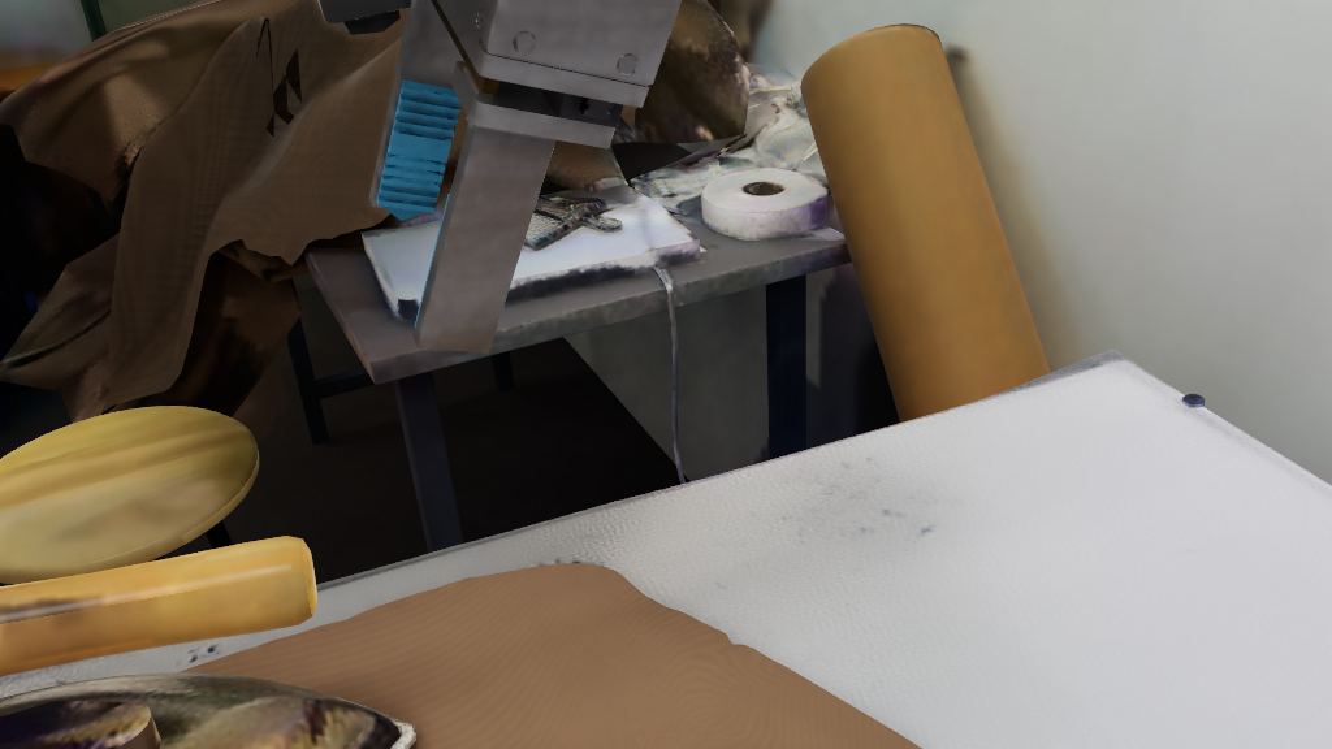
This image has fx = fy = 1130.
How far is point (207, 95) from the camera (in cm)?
115.9
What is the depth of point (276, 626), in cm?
37.8
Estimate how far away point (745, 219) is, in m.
1.045
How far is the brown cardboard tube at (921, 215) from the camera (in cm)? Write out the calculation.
True size ≈ 12.7 cm
Edge pixels: (845, 240), (989, 193)
Size in pixels = √((989 - 845)² + (240 - 193)²) = 151 px
Distance = focal length × true size / size in pixels = 1130 × 12.7 / 151 = 95.0 cm
